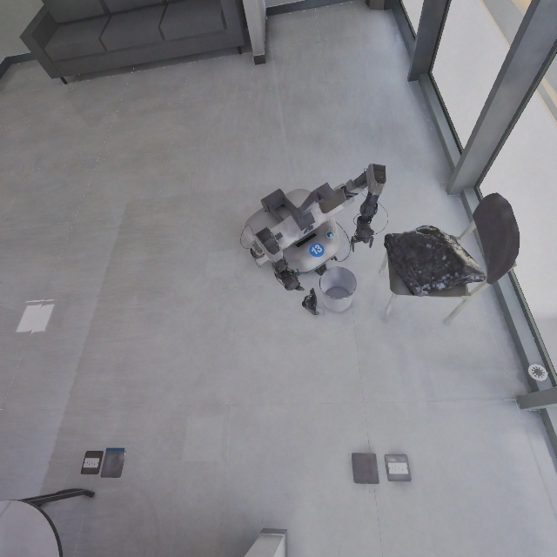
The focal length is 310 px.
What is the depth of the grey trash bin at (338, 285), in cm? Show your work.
True size ≈ 29.9 cm
Endpoints: (338, 266), (338, 311)
Size in the image = 311 - 266 = 45 px
Depth = focal length * true size / size in the image = 310 * 29.9 / 45 = 206.0 cm
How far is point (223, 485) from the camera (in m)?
1.69
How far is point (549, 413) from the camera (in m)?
1.57
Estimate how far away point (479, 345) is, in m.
1.82
